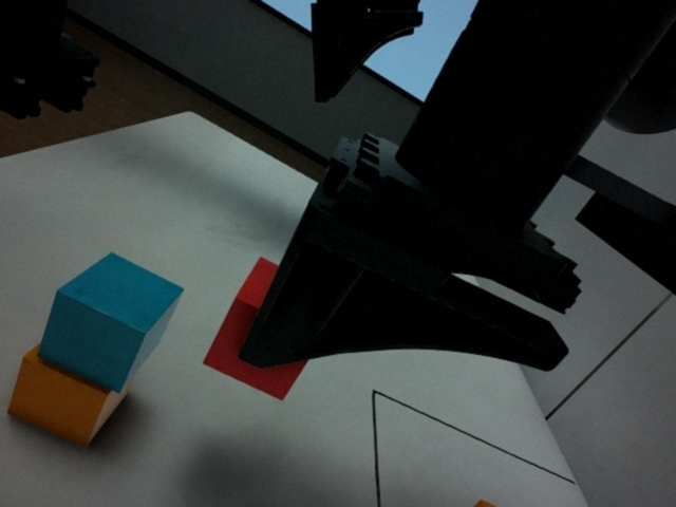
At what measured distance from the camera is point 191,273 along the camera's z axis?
0.36 metres

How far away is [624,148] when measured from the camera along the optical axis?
0.56 m

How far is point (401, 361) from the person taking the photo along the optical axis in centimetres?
41.9

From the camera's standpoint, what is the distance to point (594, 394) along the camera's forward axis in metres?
0.43

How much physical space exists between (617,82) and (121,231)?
14.12 inches

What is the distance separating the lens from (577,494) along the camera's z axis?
387 mm

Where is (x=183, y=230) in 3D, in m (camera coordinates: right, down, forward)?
(-0.152, -0.022, 0.410)

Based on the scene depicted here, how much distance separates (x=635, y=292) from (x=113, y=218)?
0.52 metres

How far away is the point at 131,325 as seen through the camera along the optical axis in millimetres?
178

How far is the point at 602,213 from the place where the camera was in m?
0.19

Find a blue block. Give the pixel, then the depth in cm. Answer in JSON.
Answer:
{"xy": [90, 341], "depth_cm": 18.2}

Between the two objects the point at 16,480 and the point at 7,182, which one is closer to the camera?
the point at 16,480

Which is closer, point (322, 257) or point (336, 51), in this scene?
point (322, 257)

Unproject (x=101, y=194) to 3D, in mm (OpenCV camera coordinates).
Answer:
(-220, -55, 390)

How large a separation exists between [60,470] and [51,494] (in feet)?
0.04

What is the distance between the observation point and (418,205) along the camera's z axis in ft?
0.43

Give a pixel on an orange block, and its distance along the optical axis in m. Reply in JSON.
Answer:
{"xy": [62, 410], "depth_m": 0.197}

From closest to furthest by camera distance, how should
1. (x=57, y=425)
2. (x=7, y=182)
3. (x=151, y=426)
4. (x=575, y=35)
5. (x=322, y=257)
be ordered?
(x=575, y=35)
(x=322, y=257)
(x=57, y=425)
(x=151, y=426)
(x=7, y=182)

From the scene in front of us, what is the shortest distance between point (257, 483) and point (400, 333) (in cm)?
14.5
